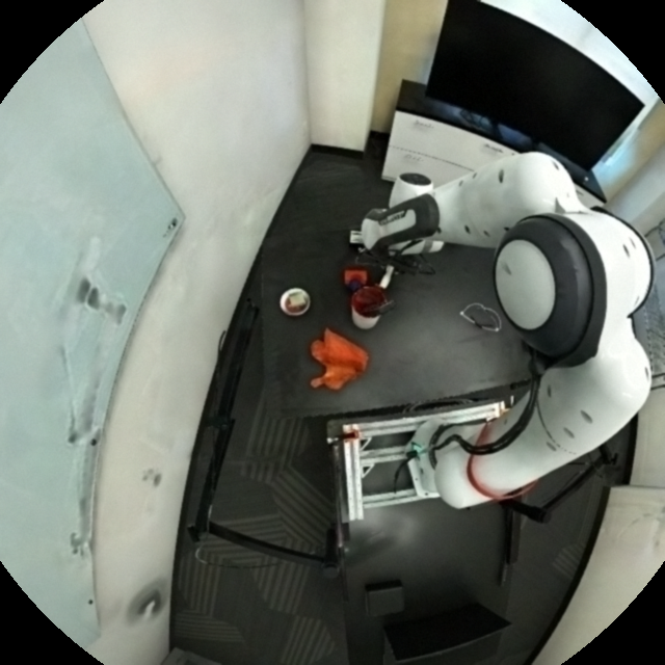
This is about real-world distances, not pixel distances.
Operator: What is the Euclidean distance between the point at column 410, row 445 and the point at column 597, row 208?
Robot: Roughly 66.4 cm.
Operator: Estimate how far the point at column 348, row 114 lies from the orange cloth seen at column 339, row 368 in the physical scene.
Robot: They're about 204.2 cm apart.
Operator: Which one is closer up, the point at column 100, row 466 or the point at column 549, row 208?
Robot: Going with the point at column 549, row 208.
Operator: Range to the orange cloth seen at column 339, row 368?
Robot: It's about 73.4 cm away.
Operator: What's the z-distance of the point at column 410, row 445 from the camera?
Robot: 67.7 cm from the camera.
